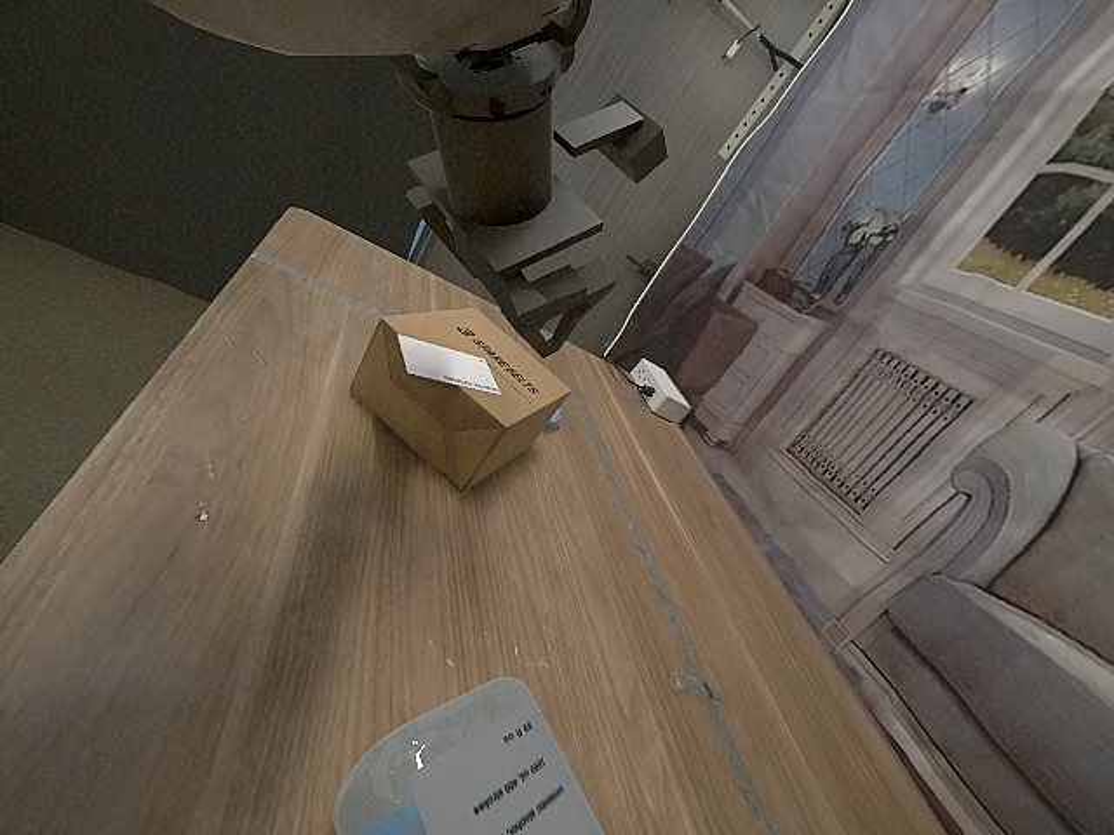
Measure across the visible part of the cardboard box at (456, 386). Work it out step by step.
Real size: about 19.7 cm
Edge pixels: (381, 316), (524, 450)
Size in the image = sqrt((524 - 381)^2 + (450 - 316)^2) = 196 px
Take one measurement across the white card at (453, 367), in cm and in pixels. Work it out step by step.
Real size: about 8.7 cm
Edge pixels: (402, 353), (494, 379)
Size in the image = sqrt((494 - 402)^2 + (379 - 353)^2) = 96 px
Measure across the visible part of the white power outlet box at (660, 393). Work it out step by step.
Real size: about 15.4 cm
Edge pixels: (638, 363), (680, 422)
Size in the image = sqrt((680 - 638)^2 + (422 - 363)^2) = 72 px
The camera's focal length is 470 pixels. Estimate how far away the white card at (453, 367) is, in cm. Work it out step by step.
Distance = focal length * real size / size in the image = 470 * 8.7 / 96 = 42.6 cm
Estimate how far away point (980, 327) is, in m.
0.557
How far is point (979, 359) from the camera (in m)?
0.553
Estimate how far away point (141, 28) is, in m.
1.322
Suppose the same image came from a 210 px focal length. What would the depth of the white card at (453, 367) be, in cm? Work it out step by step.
Distance = focal length * real size / size in the image = 210 * 8.7 / 96 = 19.0 cm
